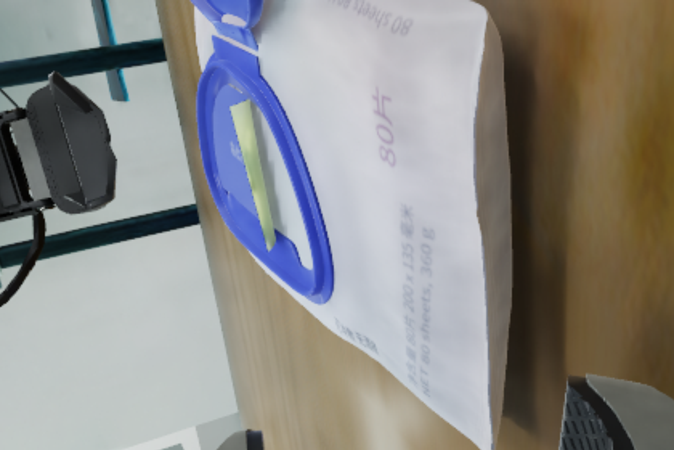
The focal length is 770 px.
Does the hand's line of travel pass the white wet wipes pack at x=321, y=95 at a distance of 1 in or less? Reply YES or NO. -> NO.
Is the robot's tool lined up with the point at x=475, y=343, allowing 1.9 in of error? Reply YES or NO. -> YES.
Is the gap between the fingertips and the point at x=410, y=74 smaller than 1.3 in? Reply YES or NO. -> NO.
